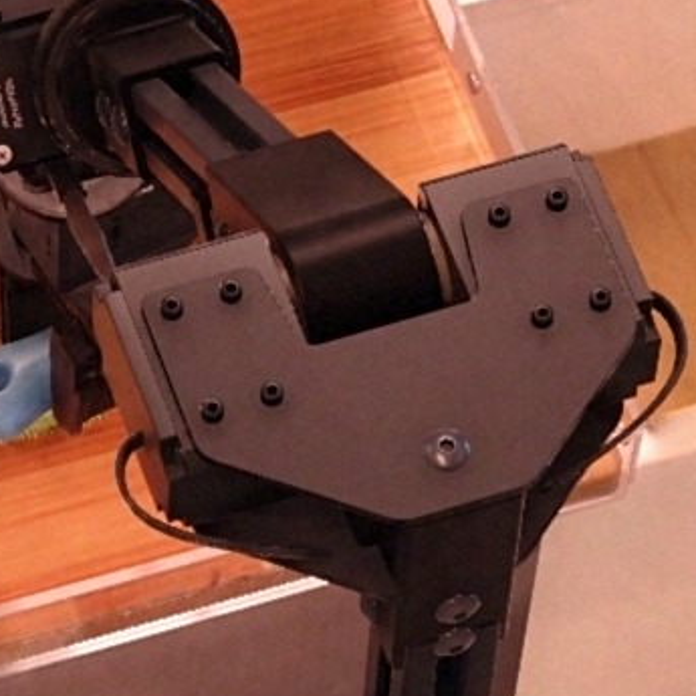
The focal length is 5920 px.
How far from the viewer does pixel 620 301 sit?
114.5 centimetres

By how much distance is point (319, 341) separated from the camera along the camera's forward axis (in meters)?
1.15

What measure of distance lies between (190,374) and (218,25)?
0.21m

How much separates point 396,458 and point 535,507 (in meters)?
0.04

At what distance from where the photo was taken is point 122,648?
1.65m

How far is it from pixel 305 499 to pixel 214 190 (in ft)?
0.26

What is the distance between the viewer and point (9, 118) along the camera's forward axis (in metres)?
1.32

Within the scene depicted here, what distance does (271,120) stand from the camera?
1.24 metres

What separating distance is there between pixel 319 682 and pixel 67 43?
16.99 inches

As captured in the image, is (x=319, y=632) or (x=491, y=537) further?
(x=319, y=632)

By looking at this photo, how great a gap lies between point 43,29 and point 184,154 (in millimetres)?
88

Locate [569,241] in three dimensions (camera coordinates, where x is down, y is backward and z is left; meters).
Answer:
(-0.021, -1.151, -0.043)

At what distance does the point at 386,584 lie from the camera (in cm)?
114.6

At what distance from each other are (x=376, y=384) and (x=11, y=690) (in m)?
0.53

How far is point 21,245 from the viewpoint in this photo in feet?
4.95

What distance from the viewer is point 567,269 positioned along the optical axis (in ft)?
3.77

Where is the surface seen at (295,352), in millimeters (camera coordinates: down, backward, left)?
(1, -1136, 10)

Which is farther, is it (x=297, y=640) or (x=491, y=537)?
(x=297, y=640)

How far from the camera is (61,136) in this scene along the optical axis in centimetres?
132.1

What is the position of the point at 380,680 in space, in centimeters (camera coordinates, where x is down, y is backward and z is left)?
(6.8, -120.1, -0.7)
